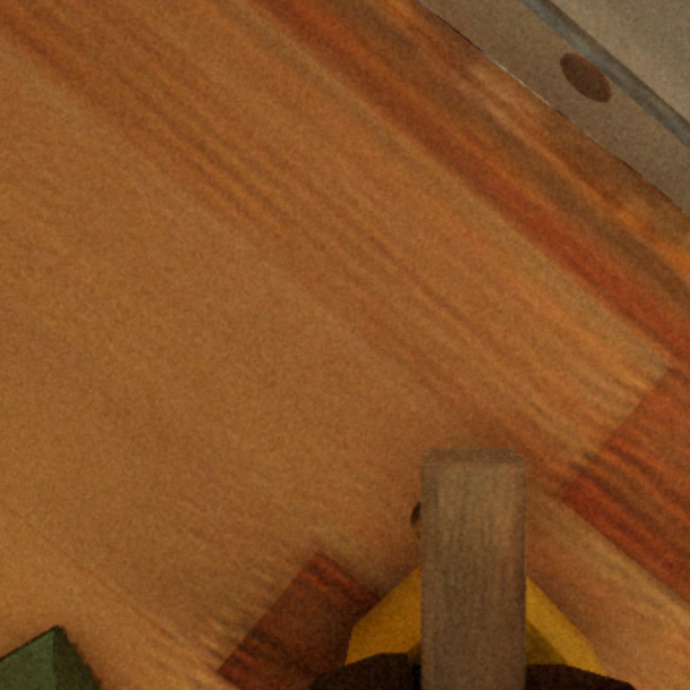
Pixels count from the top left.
What distance is the point at 560,586 from the camera at in inches? Looks like 4.4 inches.
Camera distance of the point at 667,359 in inches? About 4.2 inches.
From the camera, how far is the point at 375,213 in inches? Maybe 4.5 inches.
How far back from the lens is the point at 229,105 in inches? Depth: 4.6 inches.
Say how far the point at 361,519 is from the point at 229,105. In inches, please. About 2.8 inches, straight-line.
i need the depth for the point at 127,265
In inches, please. It's roughly 4.7 inches from the lens.
What depth would a depth sensor at the camera report for the point at 369,560 in inches? The point at 369,560 sits about 4.5 inches away.
How far would I have to move to get from the point at 560,586 to the point at 369,560 in a straight line in inches? My estimate is 1.3 inches.
